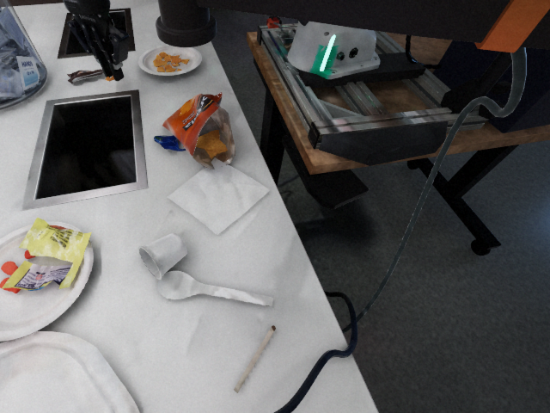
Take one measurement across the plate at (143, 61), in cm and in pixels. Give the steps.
Real size: about 15.0 cm
Opposite edges: (138, 60), (201, 60)
Apparent size = 201 - 138 = 63 px
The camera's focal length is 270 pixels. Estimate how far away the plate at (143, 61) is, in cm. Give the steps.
Depth = focal length * real size / apparent size = 270 * 15.0 / 63 = 64.3 cm
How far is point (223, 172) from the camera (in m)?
0.463
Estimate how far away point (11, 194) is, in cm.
43.1
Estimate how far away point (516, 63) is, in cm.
14.6
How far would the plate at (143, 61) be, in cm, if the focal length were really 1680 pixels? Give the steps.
Depth = focal length * real size / apparent size = 1680 * 15.0 / 63 = 400.0 cm
